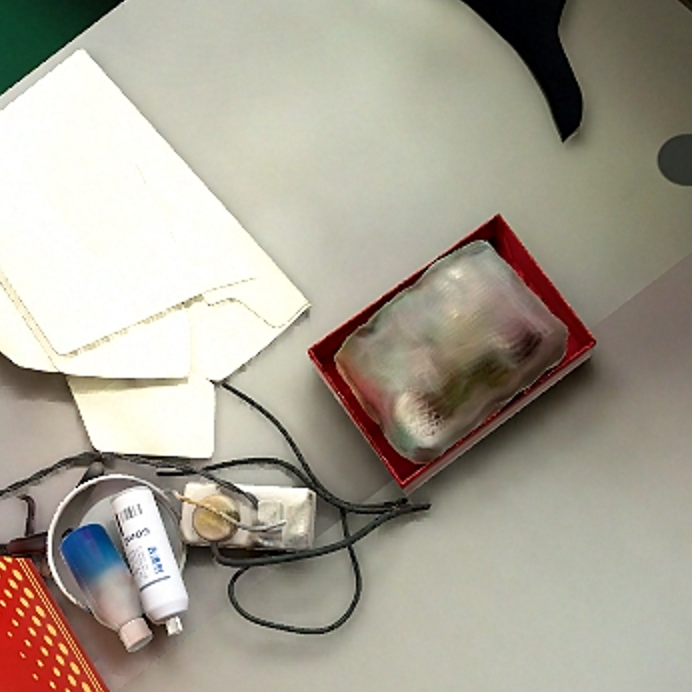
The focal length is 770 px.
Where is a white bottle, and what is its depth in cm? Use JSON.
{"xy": [161, 599], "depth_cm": 66.2}
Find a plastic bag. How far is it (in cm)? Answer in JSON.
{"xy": [399, 373], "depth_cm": 66.0}
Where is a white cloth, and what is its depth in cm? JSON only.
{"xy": [109, 277], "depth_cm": 78.1}
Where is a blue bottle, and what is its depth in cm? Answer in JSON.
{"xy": [117, 605], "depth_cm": 66.5}
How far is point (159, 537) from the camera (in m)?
0.689
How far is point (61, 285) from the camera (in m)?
0.776
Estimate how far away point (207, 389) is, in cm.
74.6
